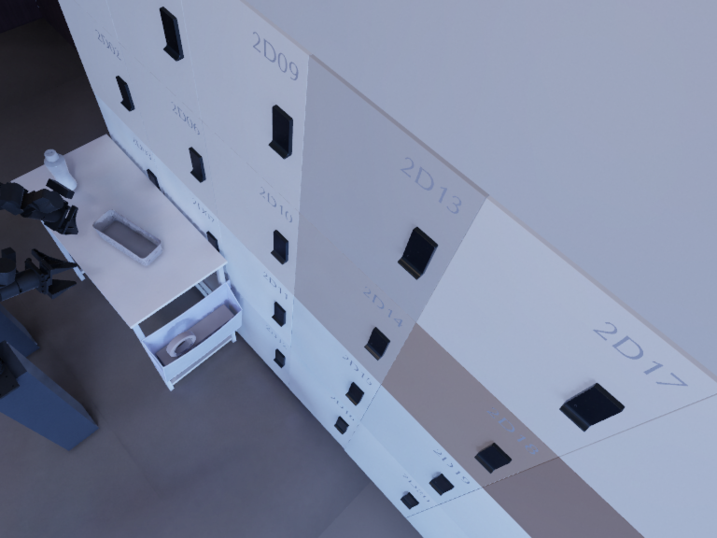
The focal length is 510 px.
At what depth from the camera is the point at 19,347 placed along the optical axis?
7.374ft

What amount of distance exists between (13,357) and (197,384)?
2.933 ft

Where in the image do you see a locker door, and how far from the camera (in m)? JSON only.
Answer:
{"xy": [100, 73], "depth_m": 1.716}

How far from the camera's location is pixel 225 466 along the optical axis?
2.215m

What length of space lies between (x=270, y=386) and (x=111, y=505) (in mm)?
802

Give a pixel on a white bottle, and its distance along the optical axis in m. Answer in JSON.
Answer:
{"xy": [62, 166], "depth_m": 1.815}

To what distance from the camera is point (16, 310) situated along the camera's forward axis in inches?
95.68

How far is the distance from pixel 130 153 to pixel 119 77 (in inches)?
19.65

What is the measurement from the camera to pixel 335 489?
2232 millimetres

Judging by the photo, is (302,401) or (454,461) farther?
(302,401)

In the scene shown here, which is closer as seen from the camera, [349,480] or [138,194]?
[138,194]

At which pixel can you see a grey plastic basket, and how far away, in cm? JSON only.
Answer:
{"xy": [133, 247], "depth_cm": 183.6}

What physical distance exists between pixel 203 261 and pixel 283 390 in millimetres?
855

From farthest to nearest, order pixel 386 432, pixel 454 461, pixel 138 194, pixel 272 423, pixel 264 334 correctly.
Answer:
pixel 272 423, pixel 264 334, pixel 138 194, pixel 386 432, pixel 454 461

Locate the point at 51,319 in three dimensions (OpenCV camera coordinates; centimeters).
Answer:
(-148.1, 24.6, 243.2)

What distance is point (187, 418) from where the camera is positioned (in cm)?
229.2

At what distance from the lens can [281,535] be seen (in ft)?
6.934

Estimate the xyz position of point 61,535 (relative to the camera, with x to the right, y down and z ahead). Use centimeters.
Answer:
(-118.2, 105.8, 200.2)

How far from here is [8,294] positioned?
137.0 centimetres

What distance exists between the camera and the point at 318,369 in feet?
6.095
